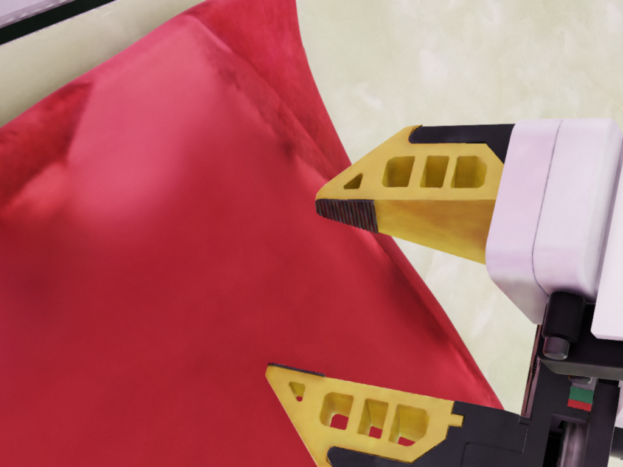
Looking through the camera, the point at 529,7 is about 613 mm away.
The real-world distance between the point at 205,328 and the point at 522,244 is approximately 149 mm.
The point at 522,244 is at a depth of 245 mm.
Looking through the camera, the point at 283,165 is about 407 mm away.
